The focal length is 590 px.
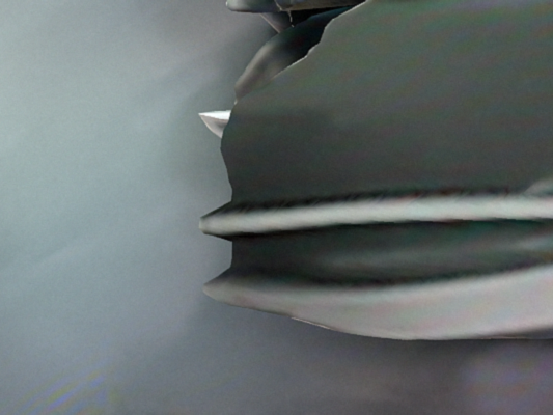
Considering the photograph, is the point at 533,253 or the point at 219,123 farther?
the point at 219,123

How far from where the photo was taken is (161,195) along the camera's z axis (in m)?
0.23

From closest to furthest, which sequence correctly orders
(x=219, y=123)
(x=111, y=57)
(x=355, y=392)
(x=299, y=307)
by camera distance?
(x=299, y=307) → (x=355, y=392) → (x=219, y=123) → (x=111, y=57)

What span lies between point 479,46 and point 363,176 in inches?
2.08

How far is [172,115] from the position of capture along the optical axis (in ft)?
0.84

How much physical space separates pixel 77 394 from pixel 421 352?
11.1 cm

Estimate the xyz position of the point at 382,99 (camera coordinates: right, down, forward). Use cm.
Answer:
(3.0, -3.0, 16.5)

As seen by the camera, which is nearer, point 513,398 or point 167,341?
point 513,398

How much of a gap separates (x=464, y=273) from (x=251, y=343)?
7.2 centimetres

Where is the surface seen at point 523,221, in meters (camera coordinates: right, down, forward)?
(0.066, 0.004, 0.158)

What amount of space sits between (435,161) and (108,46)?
20.1cm

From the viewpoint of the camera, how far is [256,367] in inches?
7.33

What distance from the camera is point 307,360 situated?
7.29 inches

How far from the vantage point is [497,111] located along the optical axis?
0.536 ft

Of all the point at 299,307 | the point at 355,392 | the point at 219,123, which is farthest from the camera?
the point at 219,123

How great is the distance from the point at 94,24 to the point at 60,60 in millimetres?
30

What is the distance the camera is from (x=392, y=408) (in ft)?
0.57

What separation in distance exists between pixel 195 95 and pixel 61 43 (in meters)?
0.10

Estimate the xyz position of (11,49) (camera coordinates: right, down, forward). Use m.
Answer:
(-0.144, -0.086, 0.314)

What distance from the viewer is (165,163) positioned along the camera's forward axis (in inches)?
9.47

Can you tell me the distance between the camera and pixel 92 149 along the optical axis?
0.829ft

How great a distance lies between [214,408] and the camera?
181 millimetres

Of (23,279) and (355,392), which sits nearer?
(355,392)
